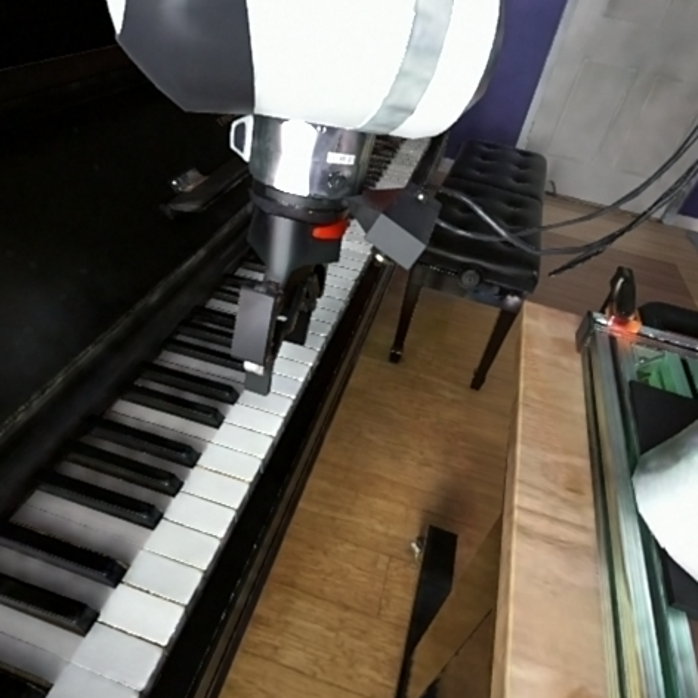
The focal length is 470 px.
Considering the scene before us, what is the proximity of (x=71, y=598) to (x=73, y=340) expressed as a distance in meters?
0.176

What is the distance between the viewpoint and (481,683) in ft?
1.831

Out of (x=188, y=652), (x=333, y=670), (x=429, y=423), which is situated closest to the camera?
(x=188, y=652)

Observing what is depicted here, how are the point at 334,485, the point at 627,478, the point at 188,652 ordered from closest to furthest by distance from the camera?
the point at 188,652 → the point at 627,478 → the point at 334,485

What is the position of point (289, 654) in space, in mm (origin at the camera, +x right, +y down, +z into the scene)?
(-117, 600, 954)

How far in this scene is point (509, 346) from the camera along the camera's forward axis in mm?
1744

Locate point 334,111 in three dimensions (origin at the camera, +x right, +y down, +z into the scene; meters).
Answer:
(-0.006, -0.114, 0.220)

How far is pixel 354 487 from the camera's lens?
1.238 m

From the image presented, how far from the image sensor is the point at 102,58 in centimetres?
40.8

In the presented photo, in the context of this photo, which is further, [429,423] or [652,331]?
[429,423]

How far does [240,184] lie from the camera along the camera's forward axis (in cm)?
57.2

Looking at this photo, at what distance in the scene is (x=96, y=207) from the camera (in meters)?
0.412

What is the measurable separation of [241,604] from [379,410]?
1.096m

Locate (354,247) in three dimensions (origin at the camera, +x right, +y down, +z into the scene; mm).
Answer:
(8, -145, 661)

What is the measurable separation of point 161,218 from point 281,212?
193mm

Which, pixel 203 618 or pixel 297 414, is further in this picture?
pixel 297 414

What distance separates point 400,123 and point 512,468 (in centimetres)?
33.1

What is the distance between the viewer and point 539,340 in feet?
1.845

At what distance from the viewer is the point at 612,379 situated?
46.9cm

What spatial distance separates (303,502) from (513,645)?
914mm

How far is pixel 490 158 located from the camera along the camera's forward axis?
5.808ft

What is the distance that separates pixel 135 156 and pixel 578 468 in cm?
52.1

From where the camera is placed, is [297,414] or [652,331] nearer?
[297,414]
